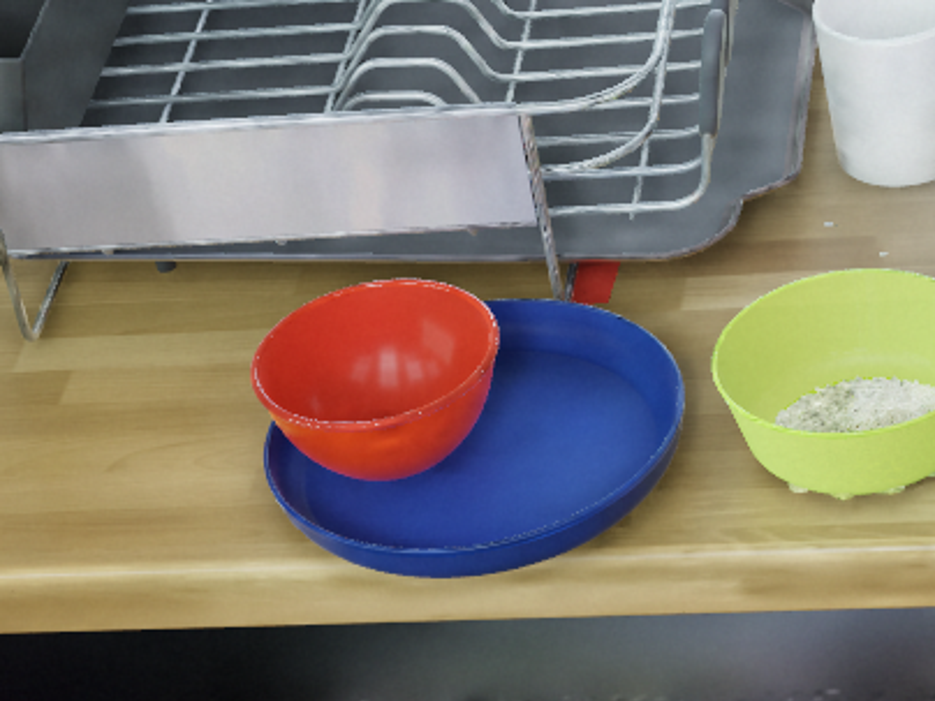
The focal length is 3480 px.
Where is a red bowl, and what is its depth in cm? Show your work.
Location: (355, 369)
Endpoints: (249, 380), (490, 380)
Span in pixels = 490 - 249 = 241 px
True span ≈ 10.4 cm
Distance = focal length × true span / span in pixels = 3480 × 10.4 / 241 = 150.2 cm
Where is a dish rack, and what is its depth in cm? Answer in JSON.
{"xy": [204, 188], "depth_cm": 157.6}
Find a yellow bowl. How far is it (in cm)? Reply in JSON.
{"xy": [801, 329], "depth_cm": 152.4}
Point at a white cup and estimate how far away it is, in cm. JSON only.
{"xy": [903, 49], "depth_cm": 160.1}
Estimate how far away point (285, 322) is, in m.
1.532
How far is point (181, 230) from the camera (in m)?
1.592
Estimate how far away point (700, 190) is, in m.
1.566
